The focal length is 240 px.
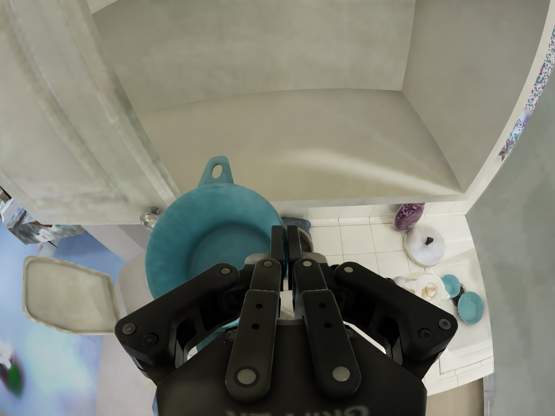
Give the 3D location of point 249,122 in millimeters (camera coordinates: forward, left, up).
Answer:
(390, 47, 143)

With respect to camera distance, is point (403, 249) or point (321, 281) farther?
point (403, 249)

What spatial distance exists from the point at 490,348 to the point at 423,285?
42.3 centimetres

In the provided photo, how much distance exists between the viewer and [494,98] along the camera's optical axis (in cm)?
17.5

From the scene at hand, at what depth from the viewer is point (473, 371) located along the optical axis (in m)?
0.457

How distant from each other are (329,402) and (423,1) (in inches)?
19.37

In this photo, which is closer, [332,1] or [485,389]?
[332,1]

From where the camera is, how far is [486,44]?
0.157 meters

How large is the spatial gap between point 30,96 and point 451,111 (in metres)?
0.501

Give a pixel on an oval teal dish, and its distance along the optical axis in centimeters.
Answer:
(469, 310), 72.2 centimeters

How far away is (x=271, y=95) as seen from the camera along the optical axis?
17.36 inches

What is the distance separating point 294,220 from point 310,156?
1.570ft

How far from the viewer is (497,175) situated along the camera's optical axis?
19.6 cm

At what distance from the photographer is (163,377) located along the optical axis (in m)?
0.060

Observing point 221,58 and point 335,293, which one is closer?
point 335,293

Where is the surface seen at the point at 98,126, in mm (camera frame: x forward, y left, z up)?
(164, 156, 71)

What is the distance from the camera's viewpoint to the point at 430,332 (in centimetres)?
6.5

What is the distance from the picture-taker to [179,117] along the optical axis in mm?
434

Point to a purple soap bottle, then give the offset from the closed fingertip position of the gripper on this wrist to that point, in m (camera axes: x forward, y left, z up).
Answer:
(405, 220), offset (0.558, -0.409, -0.021)
